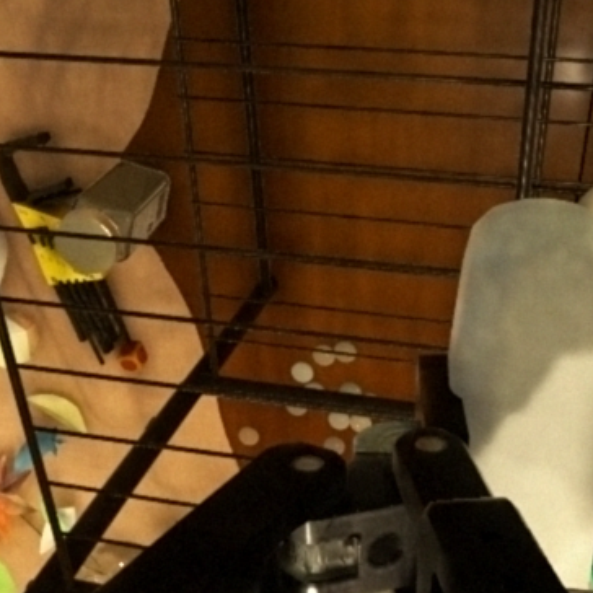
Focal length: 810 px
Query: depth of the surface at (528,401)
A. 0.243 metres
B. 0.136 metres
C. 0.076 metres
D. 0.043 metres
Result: B. 0.136 metres
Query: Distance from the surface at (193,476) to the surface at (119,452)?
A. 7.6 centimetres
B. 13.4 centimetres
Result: A. 7.6 centimetres
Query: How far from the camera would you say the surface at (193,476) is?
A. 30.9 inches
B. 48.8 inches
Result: A. 30.9 inches
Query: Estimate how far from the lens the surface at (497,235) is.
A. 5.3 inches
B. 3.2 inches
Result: A. 5.3 inches
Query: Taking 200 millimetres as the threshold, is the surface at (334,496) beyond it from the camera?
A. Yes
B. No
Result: B. No
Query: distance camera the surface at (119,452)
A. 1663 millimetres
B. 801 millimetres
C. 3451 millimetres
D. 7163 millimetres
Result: B. 801 millimetres
